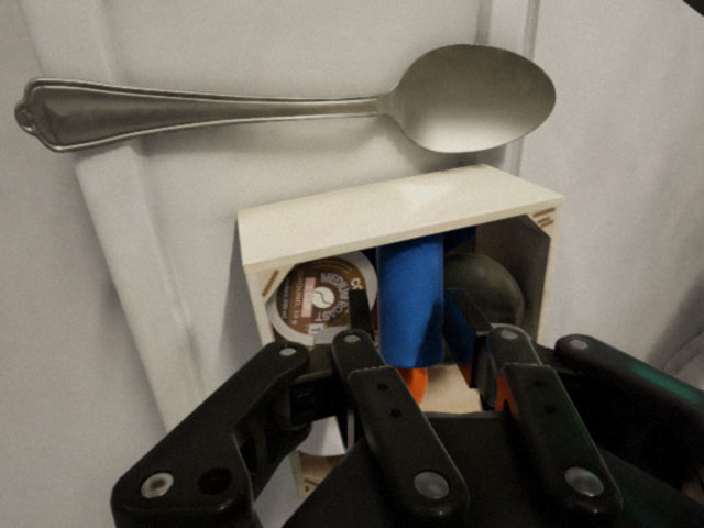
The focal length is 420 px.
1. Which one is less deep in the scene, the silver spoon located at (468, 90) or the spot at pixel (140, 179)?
the spot at pixel (140, 179)
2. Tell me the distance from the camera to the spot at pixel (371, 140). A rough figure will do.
8 inches
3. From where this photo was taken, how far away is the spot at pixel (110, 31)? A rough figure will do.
6 inches
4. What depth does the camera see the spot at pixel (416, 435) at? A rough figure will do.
3 inches
